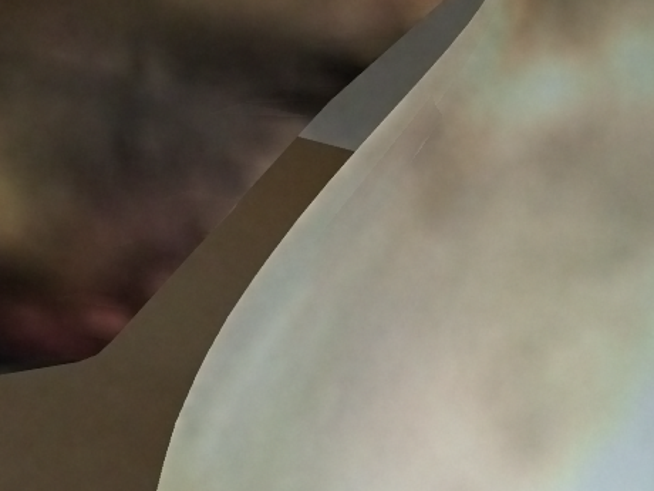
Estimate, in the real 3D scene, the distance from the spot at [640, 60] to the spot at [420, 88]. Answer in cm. 3.2 cm
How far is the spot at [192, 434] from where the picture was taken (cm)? 49.7 cm
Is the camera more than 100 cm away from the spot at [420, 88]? no
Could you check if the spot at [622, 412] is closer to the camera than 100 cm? yes
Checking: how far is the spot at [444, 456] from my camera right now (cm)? 46.4 cm
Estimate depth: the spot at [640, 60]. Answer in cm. 46.4 cm
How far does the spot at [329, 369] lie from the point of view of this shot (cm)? 47.6 cm
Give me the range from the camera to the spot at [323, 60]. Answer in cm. 49.9 cm
